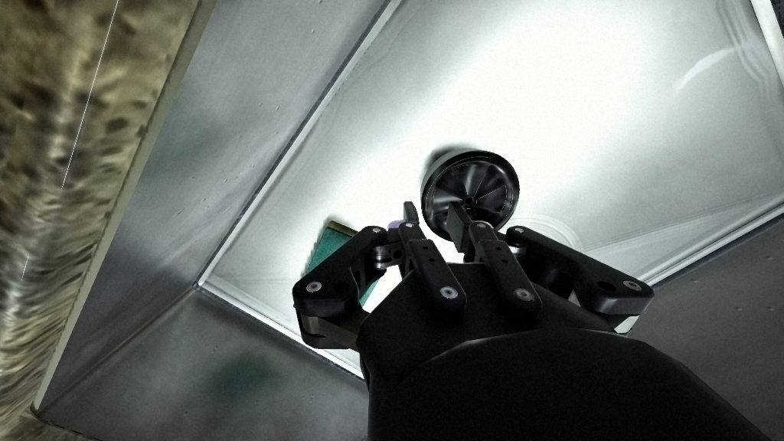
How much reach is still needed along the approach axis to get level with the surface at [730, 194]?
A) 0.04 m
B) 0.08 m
A
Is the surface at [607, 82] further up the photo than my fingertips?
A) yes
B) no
A
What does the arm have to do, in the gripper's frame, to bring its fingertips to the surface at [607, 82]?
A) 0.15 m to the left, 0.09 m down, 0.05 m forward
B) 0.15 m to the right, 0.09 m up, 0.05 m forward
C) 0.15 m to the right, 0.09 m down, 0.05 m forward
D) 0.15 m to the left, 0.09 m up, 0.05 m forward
B
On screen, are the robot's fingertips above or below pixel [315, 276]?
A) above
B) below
A
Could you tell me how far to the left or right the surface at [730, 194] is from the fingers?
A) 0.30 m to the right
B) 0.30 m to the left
A
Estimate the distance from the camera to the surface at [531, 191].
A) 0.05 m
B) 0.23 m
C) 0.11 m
B
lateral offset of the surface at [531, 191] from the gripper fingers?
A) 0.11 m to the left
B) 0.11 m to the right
B
